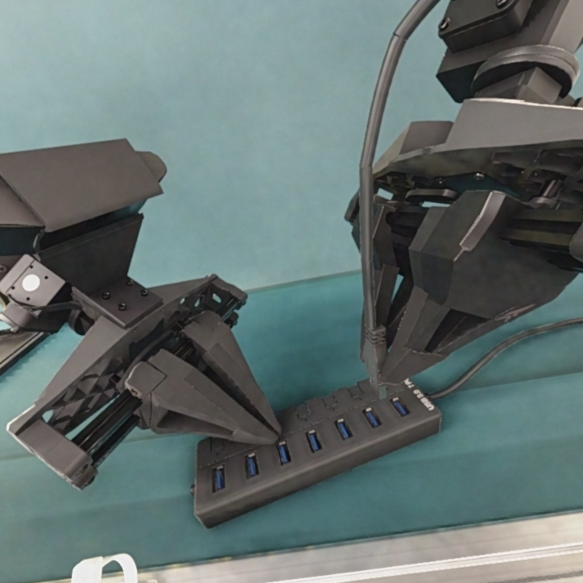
Operator: How far is the black usb hub at pixel <221, 497> from where the picture was taken?
A. 57 millimetres
B. 154 millimetres
C. 35 millimetres
D. 94 millimetres
Robot: B
Operator: How far is the black usb cable at pixel <419, 15> from me, looking through this camera?
A. 728 millimetres
B. 357 millimetres
C. 86 millimetres
D. 175 millimetres
Robot: C
Operator: Given pixel <355, 308> and the black usb plug at pixel <373, 357>, return the one closer to the camera.
A. pixel <355, 308>
B. the black usb plug at pixel <373, 357>
Robot: B
Operator: How far from the black usb plug at pixel <373, 357> is the black usb hub at pixel <221, 497>?
A. 120 millimetres
B. 182 millimetres
Robot: A
Operator: quick check: pixel <398, 236> or pixel <76, 55> closer to cam?
A. pixel <76, 55>
B. pixel <398, 236>
Robot: B
